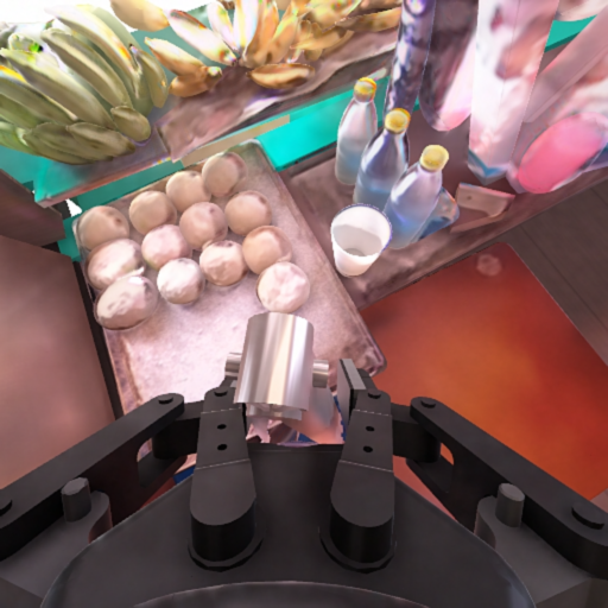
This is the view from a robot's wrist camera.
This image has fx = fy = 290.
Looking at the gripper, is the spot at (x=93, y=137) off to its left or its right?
left
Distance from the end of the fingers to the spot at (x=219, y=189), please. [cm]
41.7 cm
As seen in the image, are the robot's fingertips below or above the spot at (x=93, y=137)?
below
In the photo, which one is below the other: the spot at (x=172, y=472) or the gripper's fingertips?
the spot at (x=172, y=472)
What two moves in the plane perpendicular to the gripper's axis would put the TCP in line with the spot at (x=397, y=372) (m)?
0.171 m to the right, 0.149 m down
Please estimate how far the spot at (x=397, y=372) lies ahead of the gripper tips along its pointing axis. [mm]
354 mm
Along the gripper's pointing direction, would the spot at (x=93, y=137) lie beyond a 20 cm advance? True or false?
true
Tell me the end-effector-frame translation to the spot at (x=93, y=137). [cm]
26.0 cm to the left, 20.6 cm up, 25.5 cm forward
